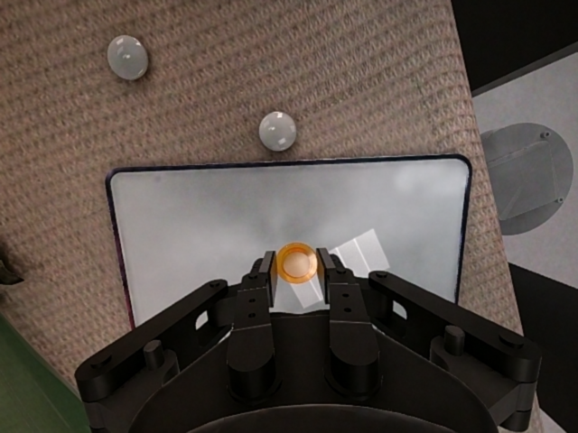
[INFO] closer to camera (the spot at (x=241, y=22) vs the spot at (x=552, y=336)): spot at (x=241, y=22)
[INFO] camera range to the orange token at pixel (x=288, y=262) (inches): 6
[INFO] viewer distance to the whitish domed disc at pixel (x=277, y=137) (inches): 7
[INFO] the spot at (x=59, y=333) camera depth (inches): 8
